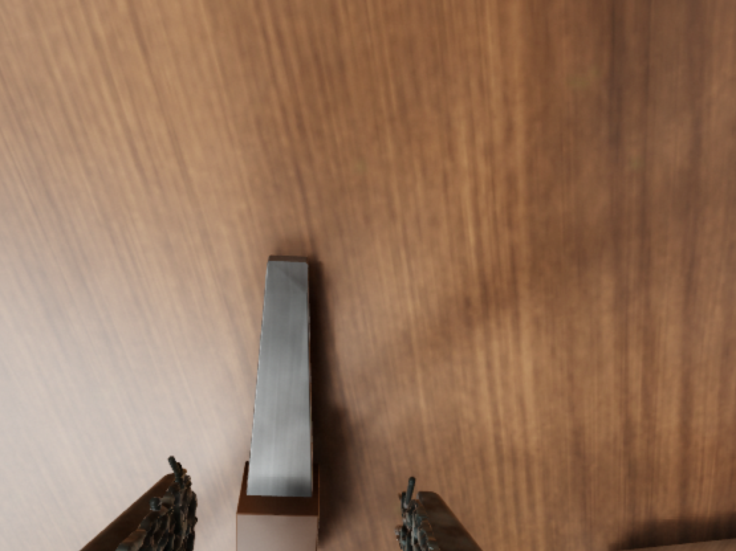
Please report the distance between the lens and the point at (171, 196).
0.097 m
Is the separation between the point at (271, 190) and the camera under 0.043 m?
no
Let me know the depth of the point at (523, 231).
0.104 m
camera distance: the point at (35, 31) less than the point at (423, 258)?
yes
Roughly how far is the point at (523, 231) from the point at (171, 196) in the actual scene?
0.059 m
What depth would a depth sensor at the camera report for the point at (612, 492)?
0.137 m
